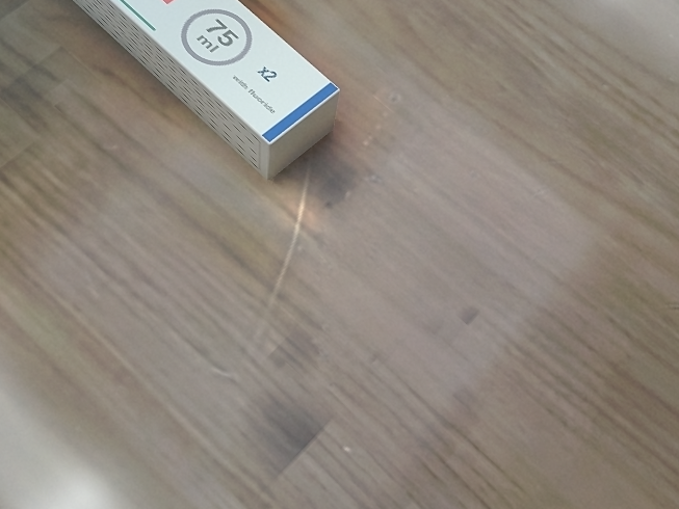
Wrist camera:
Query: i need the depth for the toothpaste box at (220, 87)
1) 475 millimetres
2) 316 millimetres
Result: 2
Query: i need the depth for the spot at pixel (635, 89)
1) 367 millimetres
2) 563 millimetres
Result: 1
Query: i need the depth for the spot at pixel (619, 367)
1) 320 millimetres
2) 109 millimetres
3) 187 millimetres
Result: 1
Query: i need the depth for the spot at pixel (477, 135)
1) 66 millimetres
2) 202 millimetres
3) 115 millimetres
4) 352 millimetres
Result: 4
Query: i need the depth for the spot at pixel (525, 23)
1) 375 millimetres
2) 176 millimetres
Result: 1
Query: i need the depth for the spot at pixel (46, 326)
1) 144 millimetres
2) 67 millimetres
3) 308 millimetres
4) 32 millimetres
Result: 3
